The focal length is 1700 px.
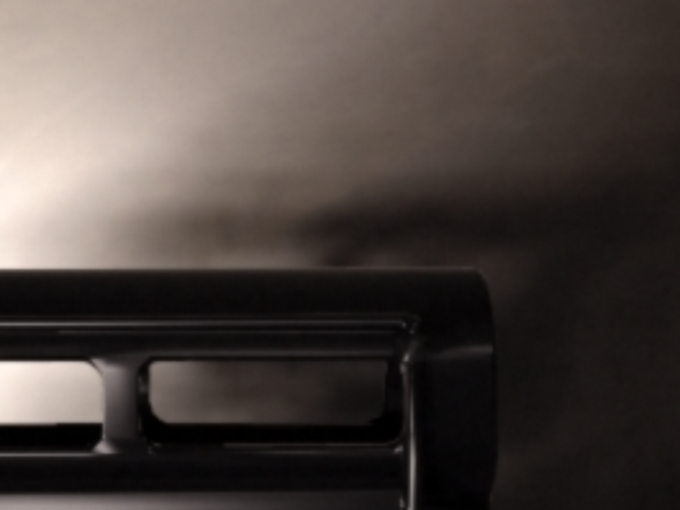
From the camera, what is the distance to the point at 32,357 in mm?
137

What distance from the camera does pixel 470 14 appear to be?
199mm

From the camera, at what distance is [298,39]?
19.7 centimetres

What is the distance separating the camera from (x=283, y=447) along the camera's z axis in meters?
0.139

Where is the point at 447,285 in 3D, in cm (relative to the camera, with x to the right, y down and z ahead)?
(0.9, 0.3, 14.4)

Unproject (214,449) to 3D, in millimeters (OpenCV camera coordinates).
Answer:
(-10, 16, 138)

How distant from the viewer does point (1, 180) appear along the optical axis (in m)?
0.195

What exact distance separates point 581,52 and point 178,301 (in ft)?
0.254

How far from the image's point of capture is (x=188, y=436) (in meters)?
0.156

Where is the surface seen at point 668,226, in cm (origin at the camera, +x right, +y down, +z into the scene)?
(3.8, -0.3, 20.1)

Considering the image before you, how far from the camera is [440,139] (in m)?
0.199

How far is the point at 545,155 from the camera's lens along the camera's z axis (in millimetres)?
200

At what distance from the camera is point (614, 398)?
0.200m

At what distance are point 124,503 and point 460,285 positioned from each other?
0.109 ft
